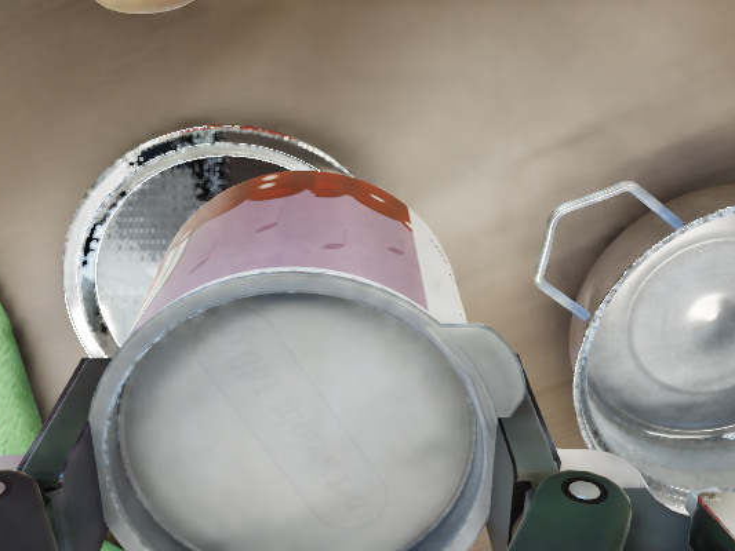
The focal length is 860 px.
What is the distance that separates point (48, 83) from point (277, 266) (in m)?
0.131

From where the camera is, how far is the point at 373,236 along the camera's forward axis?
146 millimetres

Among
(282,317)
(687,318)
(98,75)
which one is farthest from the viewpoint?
(687,318)

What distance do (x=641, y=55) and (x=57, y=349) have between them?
18.7 centimetres

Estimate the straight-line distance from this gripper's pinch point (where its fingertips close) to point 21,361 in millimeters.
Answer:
131

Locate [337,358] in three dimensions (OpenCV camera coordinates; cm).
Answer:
(-0.5, 1.3, 13.5)

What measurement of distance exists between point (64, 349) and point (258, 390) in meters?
0.142

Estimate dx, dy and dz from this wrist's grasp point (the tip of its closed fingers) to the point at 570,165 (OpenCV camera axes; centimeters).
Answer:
(6.8, -5.2, 7.9)

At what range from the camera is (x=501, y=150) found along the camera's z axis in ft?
0.781

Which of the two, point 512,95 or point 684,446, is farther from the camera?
point 684,446

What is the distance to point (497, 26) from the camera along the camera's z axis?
0.224m

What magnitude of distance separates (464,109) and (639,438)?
120mm

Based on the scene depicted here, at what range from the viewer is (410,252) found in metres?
0.149

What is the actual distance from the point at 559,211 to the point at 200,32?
103 mm

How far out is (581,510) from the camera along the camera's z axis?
0.108m

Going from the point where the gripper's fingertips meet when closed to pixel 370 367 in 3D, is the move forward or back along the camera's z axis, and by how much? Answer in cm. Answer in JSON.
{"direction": "back", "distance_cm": 2.5}

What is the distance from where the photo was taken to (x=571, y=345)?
0.255m

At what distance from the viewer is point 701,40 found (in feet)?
0.748

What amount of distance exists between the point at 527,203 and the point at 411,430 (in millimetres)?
120

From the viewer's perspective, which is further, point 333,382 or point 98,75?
point 98,75

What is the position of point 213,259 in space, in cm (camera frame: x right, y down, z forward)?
(-2.5, -0.3, 13.6)

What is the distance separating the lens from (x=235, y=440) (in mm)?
140

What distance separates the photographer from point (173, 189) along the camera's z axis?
0.778ft

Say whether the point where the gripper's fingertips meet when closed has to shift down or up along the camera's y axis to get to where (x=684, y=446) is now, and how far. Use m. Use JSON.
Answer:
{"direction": "down", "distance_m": 0.033}

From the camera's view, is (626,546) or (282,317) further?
(282,317)

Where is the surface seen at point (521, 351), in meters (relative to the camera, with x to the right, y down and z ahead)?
(0.047, 0.023, 0.265)

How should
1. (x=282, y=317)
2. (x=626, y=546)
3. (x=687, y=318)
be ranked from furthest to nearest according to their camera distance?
(x=687, y=318)
(x=282, y=317)
(x=626, y=546)
